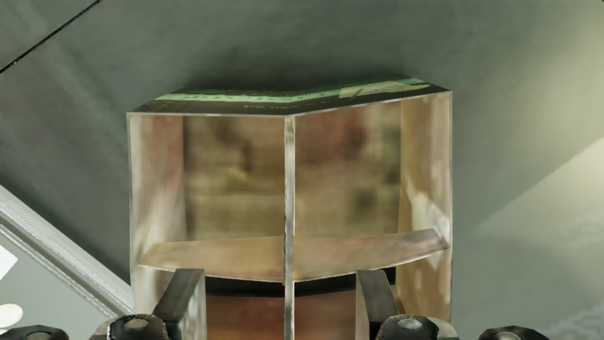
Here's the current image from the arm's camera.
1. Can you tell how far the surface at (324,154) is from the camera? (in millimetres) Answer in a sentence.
From the viewpoint of this photo, the surface at (324,154) is 347 mm away.
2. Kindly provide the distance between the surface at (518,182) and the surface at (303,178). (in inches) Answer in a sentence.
From the surface at (518,182) to the surface at (303,178) it is 4.3 in.
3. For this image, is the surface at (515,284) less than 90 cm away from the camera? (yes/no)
Yes
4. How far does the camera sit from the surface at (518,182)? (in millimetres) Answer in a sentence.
In this image, the depth of the surface at (518,182) is roughly 351 mm.
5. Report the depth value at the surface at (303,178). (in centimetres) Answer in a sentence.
From the viewpoint of this photo, the surface at (303,178) is 34.9 cm away.
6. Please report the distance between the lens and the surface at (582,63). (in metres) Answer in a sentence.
The depth of the surface at (582,63) is 0.340 m.
